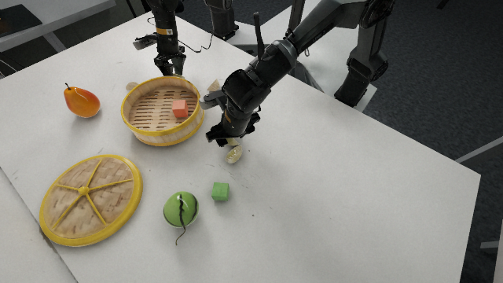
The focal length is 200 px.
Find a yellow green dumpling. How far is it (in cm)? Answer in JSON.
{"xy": [233, 158], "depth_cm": 52.6}
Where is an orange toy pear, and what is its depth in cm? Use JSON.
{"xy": [74, 98], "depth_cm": 55.9}
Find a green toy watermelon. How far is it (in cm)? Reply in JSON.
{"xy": [186, 211], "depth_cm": 41.0}
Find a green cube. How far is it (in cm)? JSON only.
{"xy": [218, 187], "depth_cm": 47.2}
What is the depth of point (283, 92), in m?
0.69
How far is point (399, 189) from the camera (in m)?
0.51
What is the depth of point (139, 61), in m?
0.76
